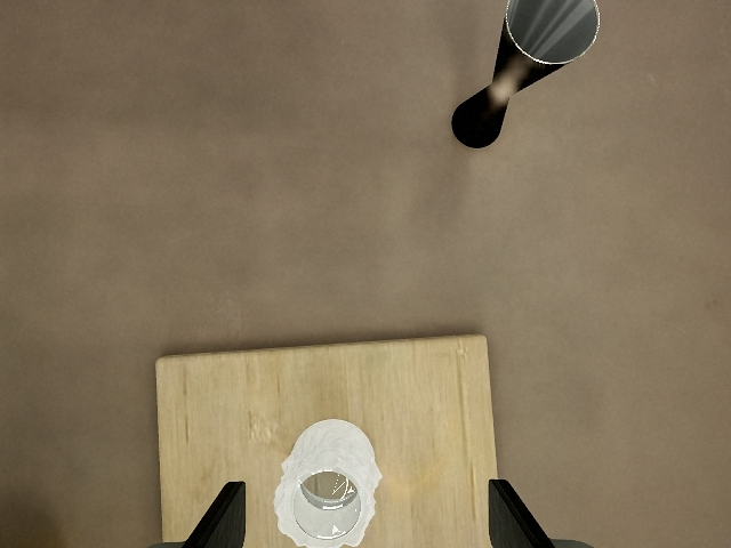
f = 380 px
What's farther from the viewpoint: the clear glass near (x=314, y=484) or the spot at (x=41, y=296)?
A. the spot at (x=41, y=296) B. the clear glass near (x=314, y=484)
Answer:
A
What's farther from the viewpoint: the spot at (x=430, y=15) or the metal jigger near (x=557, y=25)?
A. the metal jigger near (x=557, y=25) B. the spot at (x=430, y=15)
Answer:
B
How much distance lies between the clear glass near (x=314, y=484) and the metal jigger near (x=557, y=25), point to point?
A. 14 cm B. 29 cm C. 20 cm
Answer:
B
